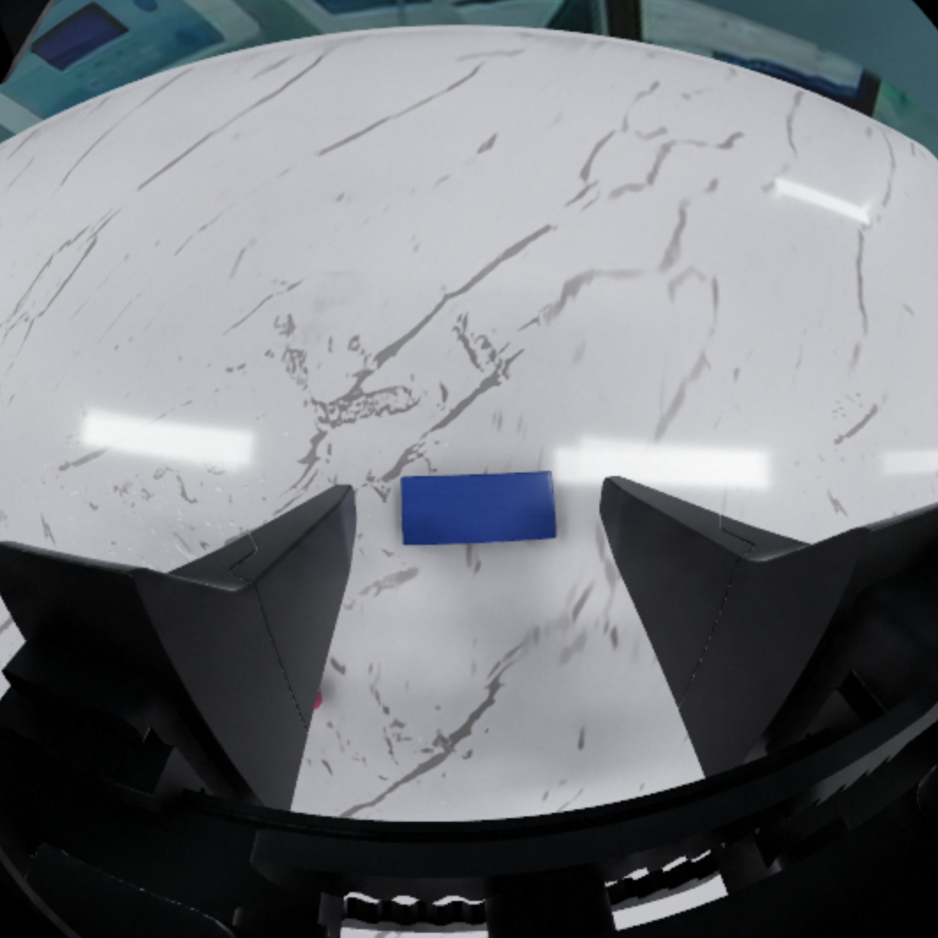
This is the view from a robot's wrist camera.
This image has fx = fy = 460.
the blue domino at (424, 503), width
=> 19 mm.
Determine the length of the blue domino at (424, 503).
=> 43 mm.
